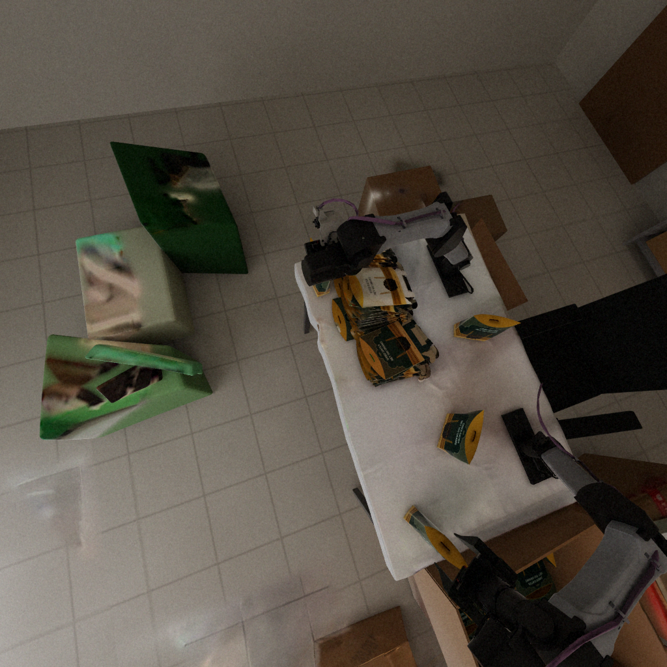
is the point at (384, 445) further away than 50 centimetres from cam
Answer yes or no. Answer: yes
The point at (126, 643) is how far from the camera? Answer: 124.7 centimetres
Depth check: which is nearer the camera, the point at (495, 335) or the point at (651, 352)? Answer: the point at (495, 335)
